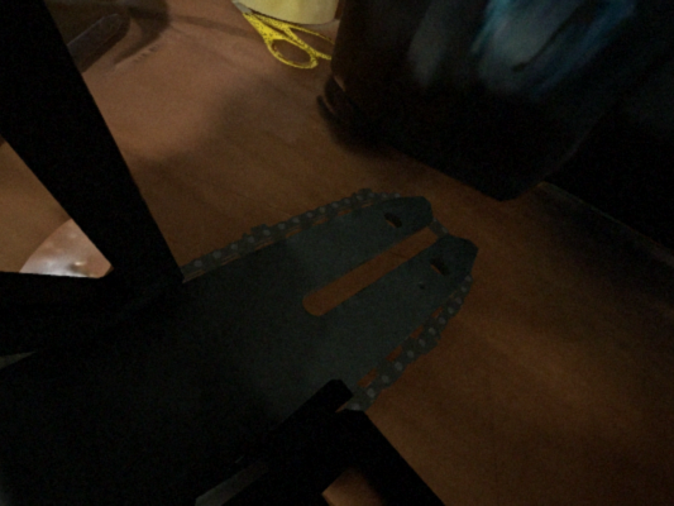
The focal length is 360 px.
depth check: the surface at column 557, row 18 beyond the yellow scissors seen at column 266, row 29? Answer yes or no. no
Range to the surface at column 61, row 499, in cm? 5.0
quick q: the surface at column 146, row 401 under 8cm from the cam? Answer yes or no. yes
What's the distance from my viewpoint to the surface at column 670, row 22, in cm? 10.8
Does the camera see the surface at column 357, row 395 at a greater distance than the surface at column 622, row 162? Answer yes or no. no
